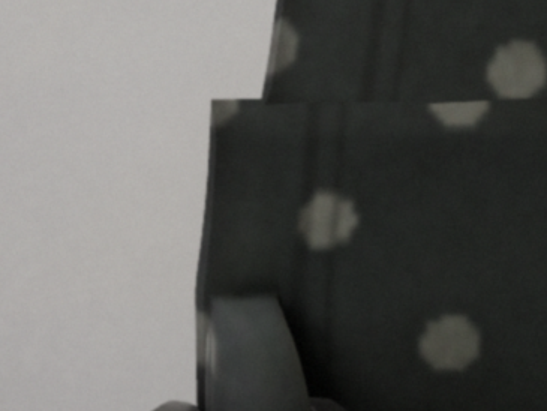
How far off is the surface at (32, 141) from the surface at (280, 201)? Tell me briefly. The distance is about 27.0 centimeters.
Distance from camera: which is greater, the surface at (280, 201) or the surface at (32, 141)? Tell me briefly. It would be the surface at (32, 141).
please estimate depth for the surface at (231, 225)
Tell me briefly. About 7.3 centimeters.
